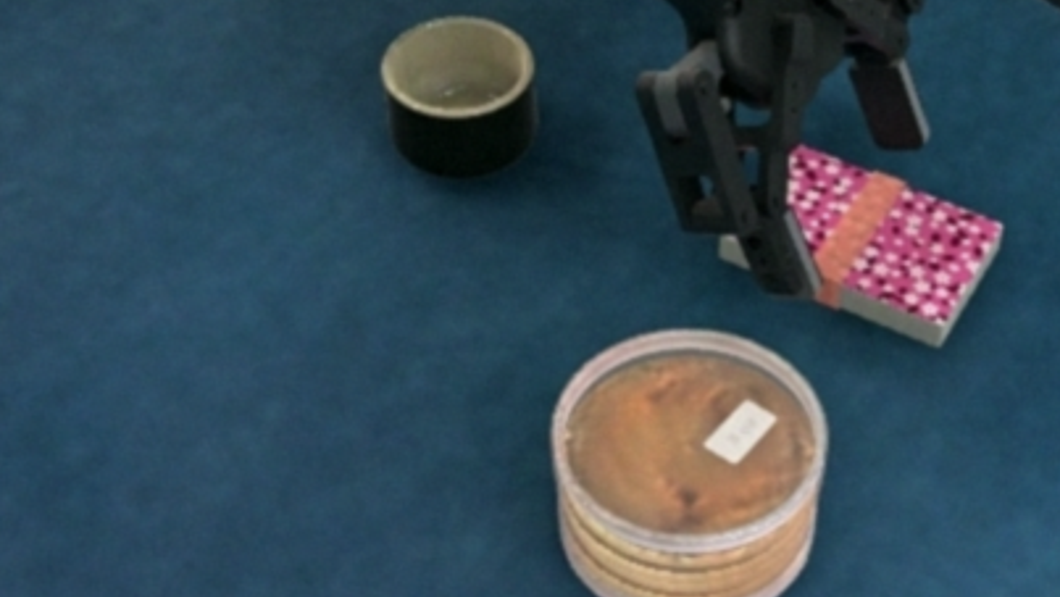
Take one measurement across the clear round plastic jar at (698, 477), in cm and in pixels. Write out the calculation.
Actual size ≈ 8.4 cm
Edges: (555, 477), (823, 477)
Size in the image = 823 − 555 = 268 px
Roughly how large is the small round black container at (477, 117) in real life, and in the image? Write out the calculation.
Actual size ≈ 6.6 cm
Edges: (453, 18), (467, 178)
Size in the image = √((467 − 453)² + (178 − 18)²) = 161 px
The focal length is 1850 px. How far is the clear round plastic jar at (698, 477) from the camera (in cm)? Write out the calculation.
Distance = focal length × actual size / size in the image = 1850 × 8.4 / 268 = 58.0 cm
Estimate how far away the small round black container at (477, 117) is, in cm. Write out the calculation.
Distance = focal length × actual size / size in the image = 1850 × 6.6 / 161 = 75.8 cm
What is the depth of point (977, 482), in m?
0.65
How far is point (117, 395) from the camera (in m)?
0.65
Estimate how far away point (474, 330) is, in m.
0.68
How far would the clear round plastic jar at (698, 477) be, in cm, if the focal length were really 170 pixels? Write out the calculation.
Distance = focal length × actual size / size in the image = 170 × 8.4 / 268 = 5.3 cm
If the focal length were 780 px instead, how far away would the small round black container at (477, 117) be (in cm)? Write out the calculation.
Distance = focal length × actual size / size in the image = 780 × 6.6 / 161 = 32.0 cm
